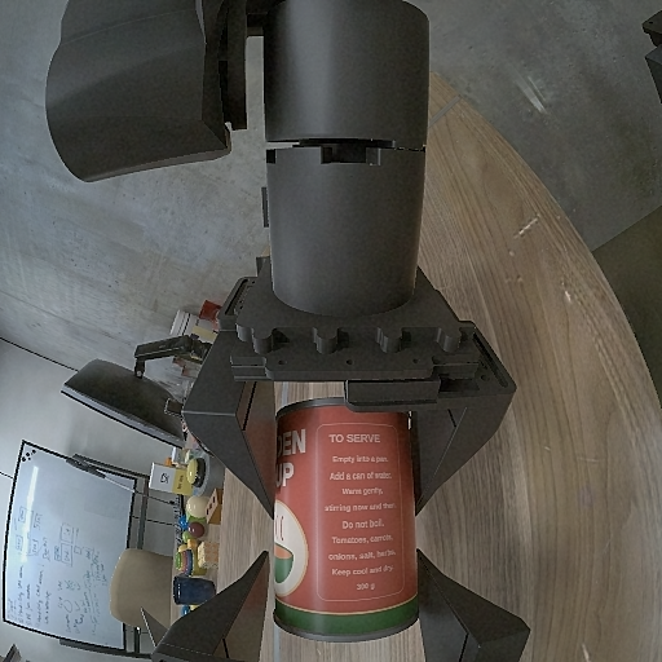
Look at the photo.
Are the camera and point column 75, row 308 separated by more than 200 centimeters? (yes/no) no
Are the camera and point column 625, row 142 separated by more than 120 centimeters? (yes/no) no
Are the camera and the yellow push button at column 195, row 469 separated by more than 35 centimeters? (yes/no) yes
